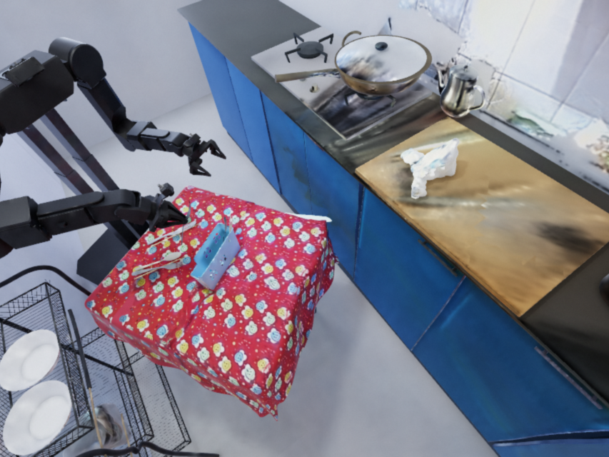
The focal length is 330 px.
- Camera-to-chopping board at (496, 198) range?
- 0.951 m
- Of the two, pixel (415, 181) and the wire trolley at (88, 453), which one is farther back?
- Pixel (415, 181)
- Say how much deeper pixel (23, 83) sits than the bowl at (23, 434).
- 0.162 m
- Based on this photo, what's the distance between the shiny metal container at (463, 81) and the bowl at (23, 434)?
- 1.584 m
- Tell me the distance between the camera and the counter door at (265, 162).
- 2.110 m
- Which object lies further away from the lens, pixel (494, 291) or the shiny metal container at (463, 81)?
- The shiny metal container at (463, 81)
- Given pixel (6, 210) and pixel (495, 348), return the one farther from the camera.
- Pixel (495, 348)
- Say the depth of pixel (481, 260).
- 0.845 m
